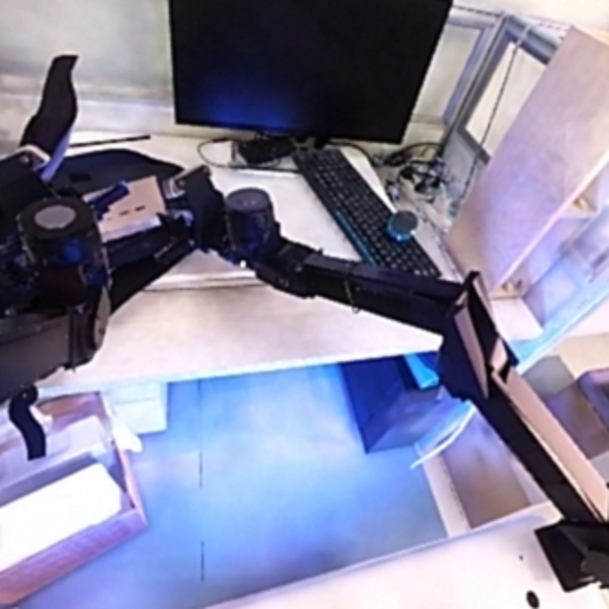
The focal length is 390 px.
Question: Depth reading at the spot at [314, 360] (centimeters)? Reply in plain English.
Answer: Around 72.0 centimeters.

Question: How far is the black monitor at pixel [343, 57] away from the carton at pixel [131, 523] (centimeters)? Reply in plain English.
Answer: I'd say 121.4 centimeters.

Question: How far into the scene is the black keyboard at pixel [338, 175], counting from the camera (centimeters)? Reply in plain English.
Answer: Estimated at 90.4 centimeters.

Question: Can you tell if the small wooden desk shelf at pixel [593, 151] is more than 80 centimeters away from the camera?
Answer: No.

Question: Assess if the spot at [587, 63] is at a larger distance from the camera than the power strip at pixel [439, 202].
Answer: No.

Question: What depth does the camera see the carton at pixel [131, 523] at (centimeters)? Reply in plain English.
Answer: Its depth is about 109.0 centimeters.

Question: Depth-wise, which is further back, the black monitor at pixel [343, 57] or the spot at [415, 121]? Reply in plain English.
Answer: The spot at [415, 121] is further.

